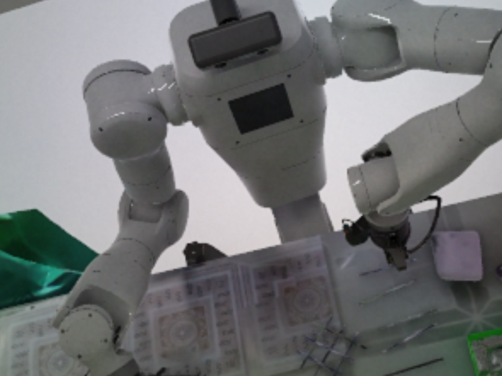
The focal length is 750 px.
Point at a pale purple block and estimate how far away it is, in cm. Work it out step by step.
Location: (448, 250)
Endpoints: (433, 256), (481, 256)
Apparent span = 481 - 433 = 48 px
Actual span ~ 8.8 cm
Distance from the camera = focal length * actual span / apparent span = 750 * 8.8 / 48 = 137.5 cm
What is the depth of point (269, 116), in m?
1.159
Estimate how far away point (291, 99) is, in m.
1.143
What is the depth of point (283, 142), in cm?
122.8
